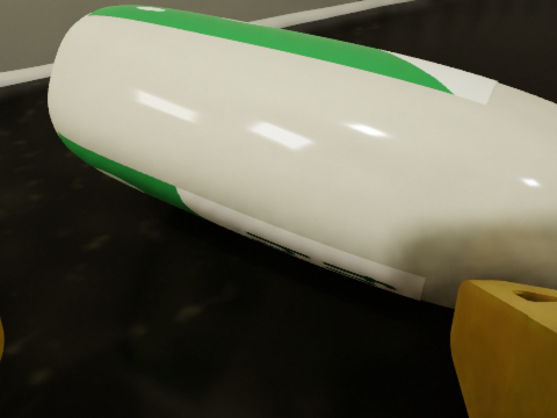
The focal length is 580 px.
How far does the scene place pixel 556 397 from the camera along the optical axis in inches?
2.54

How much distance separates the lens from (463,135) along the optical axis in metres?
0.091

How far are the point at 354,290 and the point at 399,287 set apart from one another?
0.037 meters

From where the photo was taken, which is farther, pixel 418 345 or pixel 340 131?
pixel 418 345

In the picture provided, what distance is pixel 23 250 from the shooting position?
153 millimetres

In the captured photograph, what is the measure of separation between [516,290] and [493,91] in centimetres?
3.5

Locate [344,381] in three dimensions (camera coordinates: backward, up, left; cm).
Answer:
(-11.9, -3.5, -1.3)

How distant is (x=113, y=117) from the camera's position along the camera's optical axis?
0.113m

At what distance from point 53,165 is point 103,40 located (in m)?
0.084

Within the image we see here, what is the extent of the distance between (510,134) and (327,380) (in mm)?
60

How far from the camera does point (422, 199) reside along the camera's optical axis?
0.092 m

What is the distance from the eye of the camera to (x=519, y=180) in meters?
0.090

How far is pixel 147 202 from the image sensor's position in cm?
17.0

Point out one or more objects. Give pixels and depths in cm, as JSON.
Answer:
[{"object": "white soap bottle", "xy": [313, 178], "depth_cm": 9.7}]

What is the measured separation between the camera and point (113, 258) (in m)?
0.150

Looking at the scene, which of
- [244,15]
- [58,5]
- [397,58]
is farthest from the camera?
[244,15]

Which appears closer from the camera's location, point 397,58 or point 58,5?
point 397,58

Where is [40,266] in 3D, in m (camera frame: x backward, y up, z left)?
(-0.148, -0.015, 0.061)
